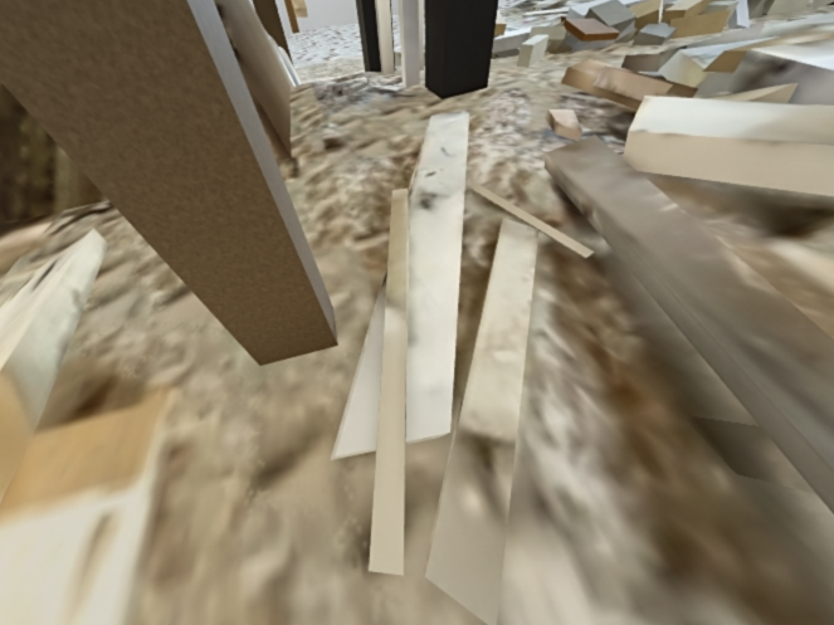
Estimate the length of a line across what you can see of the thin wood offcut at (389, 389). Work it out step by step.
Actual size: about 34.7 cm
Edge pixels: (386, 573), (394, 189)
Size in the image = sqrt((394 - 386)^2 + (573 - 189)^2) = 384 px
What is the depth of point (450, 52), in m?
0.636
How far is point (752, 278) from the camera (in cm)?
22.3
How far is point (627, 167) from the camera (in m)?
0.345
